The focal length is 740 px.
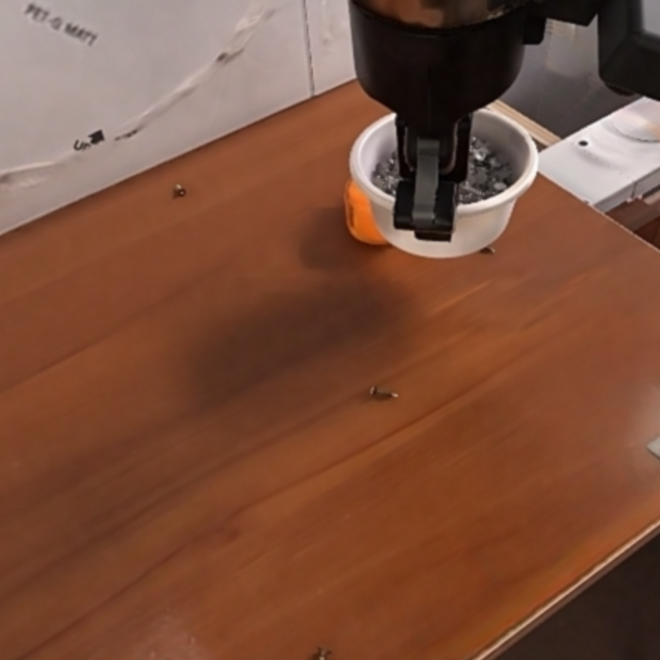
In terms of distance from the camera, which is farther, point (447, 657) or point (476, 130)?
point (476, 130)

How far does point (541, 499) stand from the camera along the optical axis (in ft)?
1.36

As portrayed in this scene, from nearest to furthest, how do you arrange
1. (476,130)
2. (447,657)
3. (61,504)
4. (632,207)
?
(447,657) < (61,504) < (476,130) < (632,207)

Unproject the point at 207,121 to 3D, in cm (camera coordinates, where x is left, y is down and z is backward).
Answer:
(10.9, -18.6, -65.6)

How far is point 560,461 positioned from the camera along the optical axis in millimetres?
429

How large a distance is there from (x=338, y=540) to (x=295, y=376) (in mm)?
118

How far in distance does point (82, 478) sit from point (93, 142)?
11.58 inches

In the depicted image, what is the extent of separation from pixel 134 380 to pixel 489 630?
0.883 ft

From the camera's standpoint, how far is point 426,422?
454mm

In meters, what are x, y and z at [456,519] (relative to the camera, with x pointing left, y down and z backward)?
(-0.069, 0.104, -0.411)

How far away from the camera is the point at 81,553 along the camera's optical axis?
0.42 meters

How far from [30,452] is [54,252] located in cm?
19.1

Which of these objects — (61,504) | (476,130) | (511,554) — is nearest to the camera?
(511,554)

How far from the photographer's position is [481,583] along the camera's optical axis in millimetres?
387

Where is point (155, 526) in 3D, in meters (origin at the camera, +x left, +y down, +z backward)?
(0.099, 0.112, -0.423)

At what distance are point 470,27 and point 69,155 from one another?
422 mm

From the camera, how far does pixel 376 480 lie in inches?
16.96

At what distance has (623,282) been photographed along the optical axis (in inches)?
20.28

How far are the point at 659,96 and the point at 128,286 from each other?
1.318 ft

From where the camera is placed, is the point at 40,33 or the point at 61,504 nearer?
the point at 61,504

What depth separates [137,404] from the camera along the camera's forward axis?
482 mm

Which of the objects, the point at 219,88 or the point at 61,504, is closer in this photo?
the point at 61,504

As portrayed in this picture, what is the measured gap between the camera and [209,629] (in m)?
0.38
